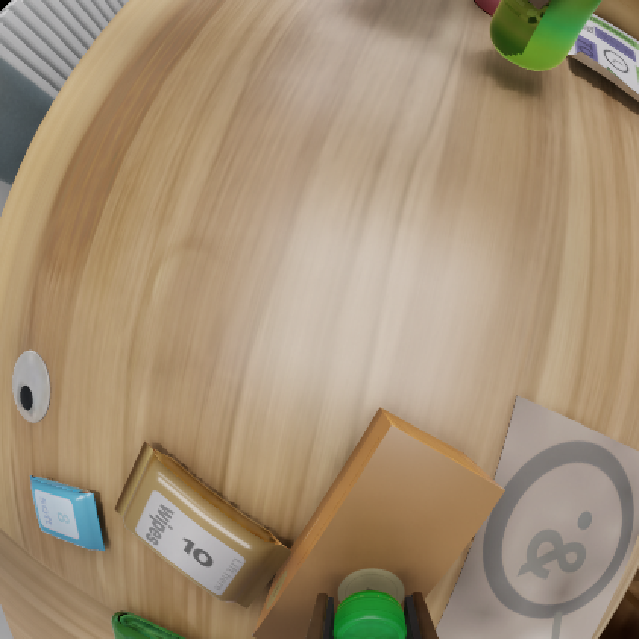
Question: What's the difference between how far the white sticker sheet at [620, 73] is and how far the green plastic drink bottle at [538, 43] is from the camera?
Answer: 51 millimetres

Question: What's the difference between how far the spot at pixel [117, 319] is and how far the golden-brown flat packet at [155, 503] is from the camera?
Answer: 50 millimetres

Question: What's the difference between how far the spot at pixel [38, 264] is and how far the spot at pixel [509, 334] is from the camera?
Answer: 58 millimetres

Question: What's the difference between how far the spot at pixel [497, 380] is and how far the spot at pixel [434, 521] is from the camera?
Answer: 76 millimetres

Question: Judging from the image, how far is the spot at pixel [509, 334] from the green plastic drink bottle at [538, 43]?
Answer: 225 millimetres

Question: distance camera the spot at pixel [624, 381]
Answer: 193 millimetres

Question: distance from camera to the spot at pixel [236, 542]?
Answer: 186 millimetres

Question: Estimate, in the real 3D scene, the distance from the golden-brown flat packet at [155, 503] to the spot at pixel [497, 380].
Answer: 244 millimetres

